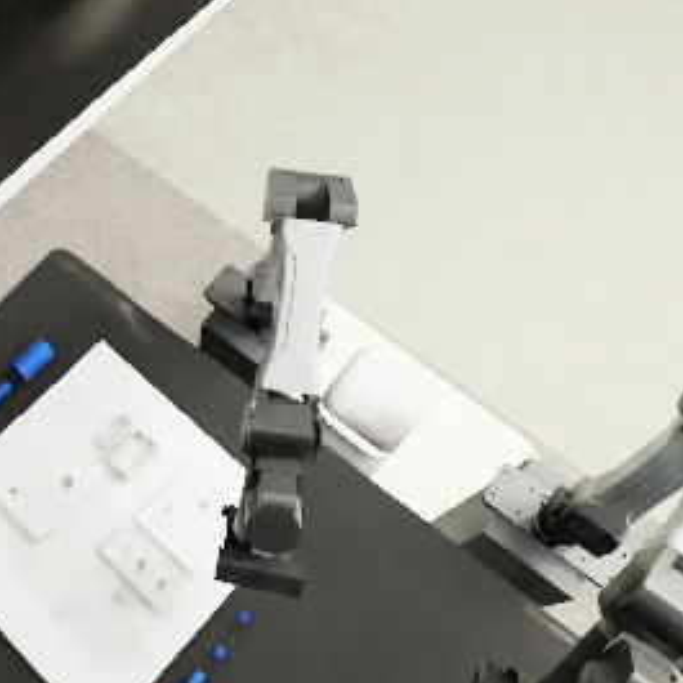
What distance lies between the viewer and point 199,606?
1111mm

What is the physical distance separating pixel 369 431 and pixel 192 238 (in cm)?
129.2

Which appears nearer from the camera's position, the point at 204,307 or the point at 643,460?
the point at 643,460

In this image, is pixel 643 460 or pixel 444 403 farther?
pixel 444 403

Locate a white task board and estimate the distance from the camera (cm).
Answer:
(117,524), 112.6 cm

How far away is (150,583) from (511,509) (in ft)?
1.68

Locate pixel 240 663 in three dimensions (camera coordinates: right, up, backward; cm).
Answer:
(-13.7, -42.1, -110.3)

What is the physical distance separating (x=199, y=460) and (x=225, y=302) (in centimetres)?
25.2

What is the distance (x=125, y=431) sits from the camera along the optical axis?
3.830ft

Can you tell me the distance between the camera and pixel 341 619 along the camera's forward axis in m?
1.16

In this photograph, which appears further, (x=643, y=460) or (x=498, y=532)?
(x=498, y=532)

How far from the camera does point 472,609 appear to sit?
1.20m

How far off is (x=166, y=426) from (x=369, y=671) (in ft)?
1.37

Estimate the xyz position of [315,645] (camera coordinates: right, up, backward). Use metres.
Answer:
(-0.043, -0.400, -1.135)

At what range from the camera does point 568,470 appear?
236.0cm

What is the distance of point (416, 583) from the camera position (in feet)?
3.93

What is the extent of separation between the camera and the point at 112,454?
3.810 ft

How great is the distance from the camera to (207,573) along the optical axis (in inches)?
44.50
